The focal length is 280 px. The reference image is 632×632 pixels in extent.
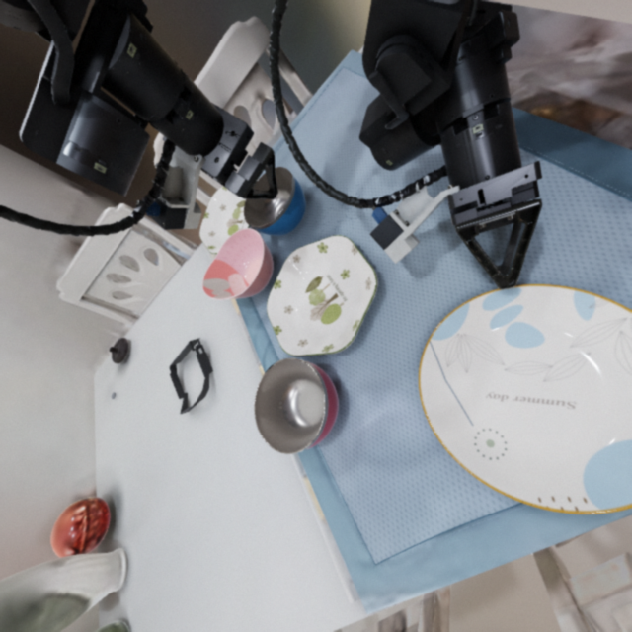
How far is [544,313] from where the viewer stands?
27.7 cm

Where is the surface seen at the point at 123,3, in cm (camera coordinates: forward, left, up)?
(19.9, 13.8, 22.5)

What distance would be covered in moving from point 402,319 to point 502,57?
258mm

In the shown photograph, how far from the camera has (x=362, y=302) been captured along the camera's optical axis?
39.0cm

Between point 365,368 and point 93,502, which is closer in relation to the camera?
point 365,368

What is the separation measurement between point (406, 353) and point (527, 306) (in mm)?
137

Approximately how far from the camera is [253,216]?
54.1 centimetres

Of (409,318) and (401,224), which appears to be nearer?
(401,224)

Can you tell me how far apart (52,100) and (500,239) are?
43.0 centimetres

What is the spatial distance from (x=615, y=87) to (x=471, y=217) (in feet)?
0.861

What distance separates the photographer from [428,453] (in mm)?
315

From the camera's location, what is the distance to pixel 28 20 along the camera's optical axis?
183mm

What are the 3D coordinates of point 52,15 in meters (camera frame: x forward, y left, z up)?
(0.166, 0.157, 0.179)

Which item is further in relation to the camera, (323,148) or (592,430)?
(323,148)

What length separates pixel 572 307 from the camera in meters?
0.261

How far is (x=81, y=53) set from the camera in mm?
200

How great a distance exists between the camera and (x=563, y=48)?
345mm

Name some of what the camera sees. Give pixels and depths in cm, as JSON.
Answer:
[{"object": "pink bowl", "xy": [238, 253], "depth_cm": 55.5}, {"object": "silver-lined magenta bowl", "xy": [283, 412], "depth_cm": 41.5}, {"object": "hexagonal white plate", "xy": [327, 313], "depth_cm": 43.4}, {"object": "chair", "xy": [94, 262], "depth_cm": 76.9}]
